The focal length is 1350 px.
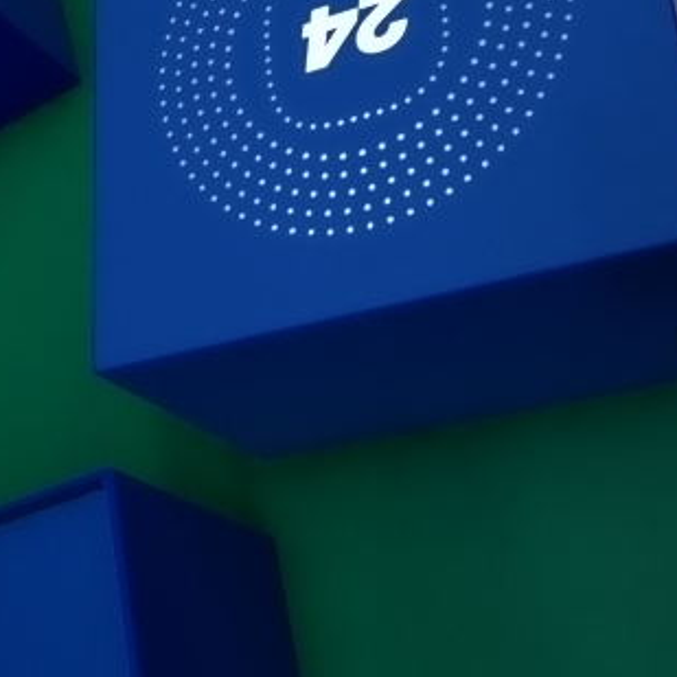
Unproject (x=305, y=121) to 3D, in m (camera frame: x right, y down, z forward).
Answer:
(-0.007, -0.044, 0.271)

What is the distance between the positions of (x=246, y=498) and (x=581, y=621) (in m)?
0.088

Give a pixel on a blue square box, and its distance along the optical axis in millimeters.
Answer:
(535, 191), 246 millimeters

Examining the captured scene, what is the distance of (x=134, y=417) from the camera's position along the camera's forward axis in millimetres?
359

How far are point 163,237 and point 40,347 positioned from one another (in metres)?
0.115

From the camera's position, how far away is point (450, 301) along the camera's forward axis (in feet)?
0.818

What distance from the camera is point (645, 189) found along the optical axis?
0.779 ft

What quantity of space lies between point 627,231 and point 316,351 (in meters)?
0.067

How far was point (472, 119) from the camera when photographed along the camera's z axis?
0.256 m

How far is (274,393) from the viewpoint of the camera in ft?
0.955

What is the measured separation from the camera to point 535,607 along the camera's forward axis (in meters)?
0.301

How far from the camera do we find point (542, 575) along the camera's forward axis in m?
0.303

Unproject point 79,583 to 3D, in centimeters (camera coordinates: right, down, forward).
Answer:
(-5.0, 4.8, 26.5)

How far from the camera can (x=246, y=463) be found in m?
0.341
